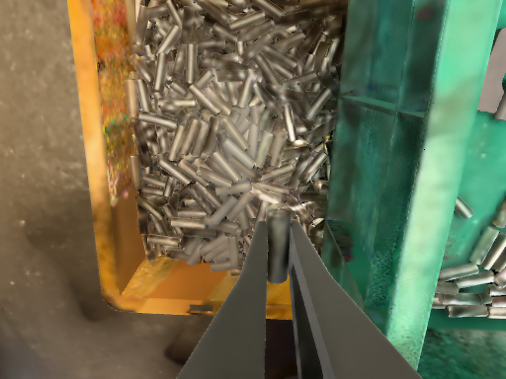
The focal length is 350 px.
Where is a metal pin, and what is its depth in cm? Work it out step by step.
Location: (272, 107)
Endpoints: (254, 84), (280, 114)
Apparent span = sqrt((280 - 254)**2 + (114 - 84)**2) = 40 px
True span ~ 3.3 cm
Depth = focal length * true span / apparent span = 350 * 3.3 / 40 = 28.9 cm
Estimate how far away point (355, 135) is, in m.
0.267
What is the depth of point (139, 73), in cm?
31.2
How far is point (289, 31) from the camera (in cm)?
31.8
